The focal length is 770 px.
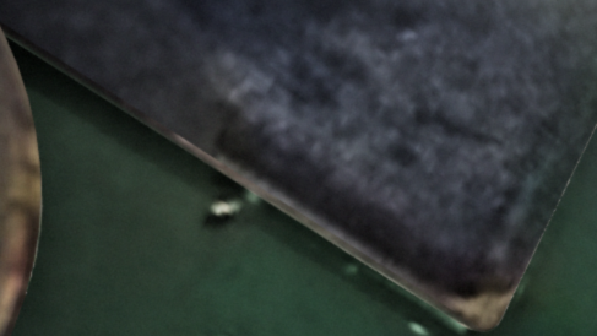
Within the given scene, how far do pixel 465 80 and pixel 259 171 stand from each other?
5.2cm

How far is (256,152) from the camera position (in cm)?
15.5

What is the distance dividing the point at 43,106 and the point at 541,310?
11.8 cm

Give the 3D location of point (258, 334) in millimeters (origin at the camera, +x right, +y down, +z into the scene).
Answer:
(-8, 34, 159)

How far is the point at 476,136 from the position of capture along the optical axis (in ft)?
0.56

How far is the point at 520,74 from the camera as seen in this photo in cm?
17.5

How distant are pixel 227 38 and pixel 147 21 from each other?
0.050ft

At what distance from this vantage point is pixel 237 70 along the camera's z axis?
15.5 cm

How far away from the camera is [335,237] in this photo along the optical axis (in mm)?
159

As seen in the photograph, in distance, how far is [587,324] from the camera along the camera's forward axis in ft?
0.60

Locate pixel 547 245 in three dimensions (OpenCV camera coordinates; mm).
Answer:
(60, 19, 182)

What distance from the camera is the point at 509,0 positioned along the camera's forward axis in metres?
0.18

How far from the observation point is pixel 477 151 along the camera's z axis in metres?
0.17

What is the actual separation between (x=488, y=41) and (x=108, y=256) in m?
0.09

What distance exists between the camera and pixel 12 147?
0.11 meters

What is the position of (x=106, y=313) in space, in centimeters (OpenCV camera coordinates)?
(-3.6, 2.8, 15.1)
